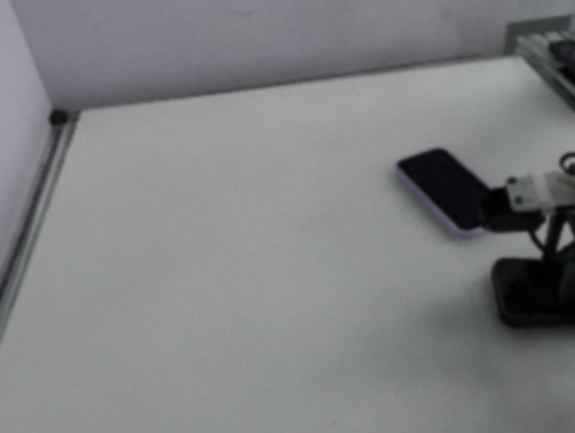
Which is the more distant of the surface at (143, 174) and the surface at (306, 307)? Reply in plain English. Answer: That would be the surface at (143, 174).
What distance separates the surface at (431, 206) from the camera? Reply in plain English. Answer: Depth: 645 mm.
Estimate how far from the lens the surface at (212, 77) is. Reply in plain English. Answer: Estimated at 942 mm.
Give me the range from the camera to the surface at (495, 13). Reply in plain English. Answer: 931 mm.
